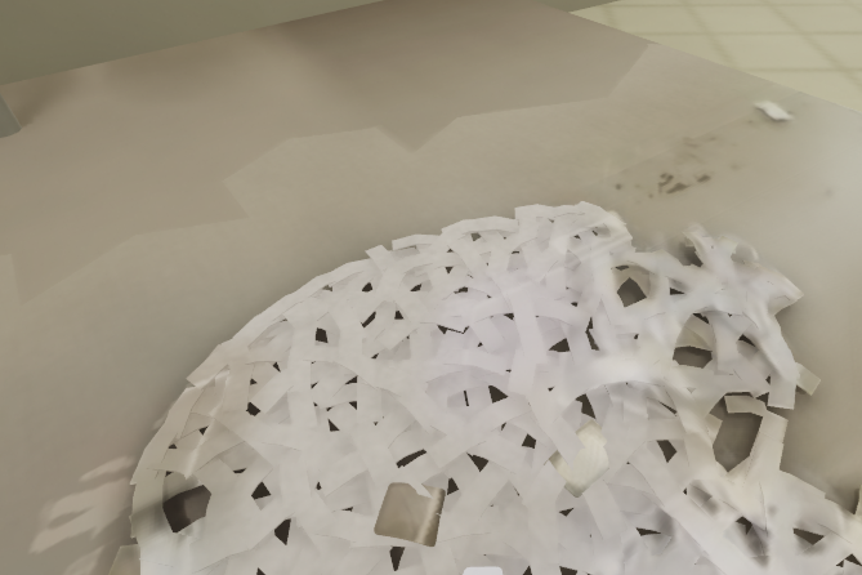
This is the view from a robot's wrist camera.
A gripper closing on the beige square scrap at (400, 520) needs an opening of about 0.5 inches.
